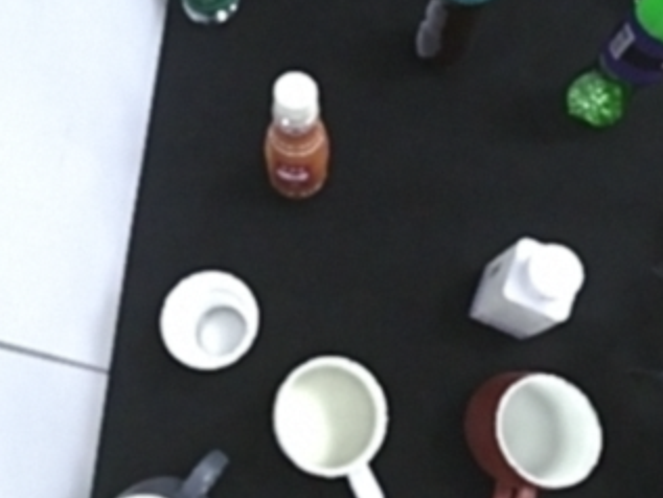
The paper cup @ (214, 337) less wide than 20 cm?
=> Yes.
How far is the paper cup @ (214, 337) located from the red mug @ (513, 434)? Reply in plain English.
=> 28.1 cm
